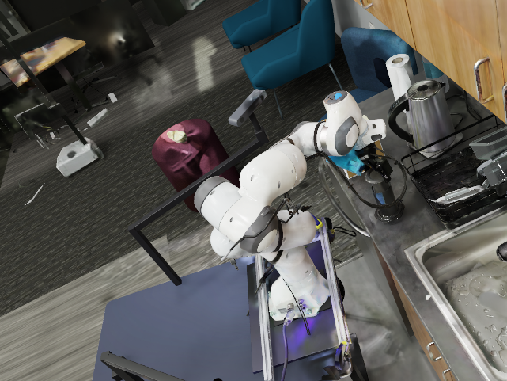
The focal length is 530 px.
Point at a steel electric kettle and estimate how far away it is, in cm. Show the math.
Location: (423, 132)
Edge pixels: (390, 128), (446, 102)
Span in pixels = √((446 - 390)² + (128 - 102)²) = 62 px
True span ≈ 21.3 cm
Depth = focal length × true span / span in pixels = 530 × 21.3 / 62 = 182.1 cm
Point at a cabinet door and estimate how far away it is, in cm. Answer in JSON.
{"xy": [387, 9], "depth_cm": 156.3}
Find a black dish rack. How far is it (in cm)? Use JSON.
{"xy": [441, 177], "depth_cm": 176.6}
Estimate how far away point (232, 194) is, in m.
1.22
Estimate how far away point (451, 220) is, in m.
1.63
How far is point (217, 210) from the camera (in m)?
1.21
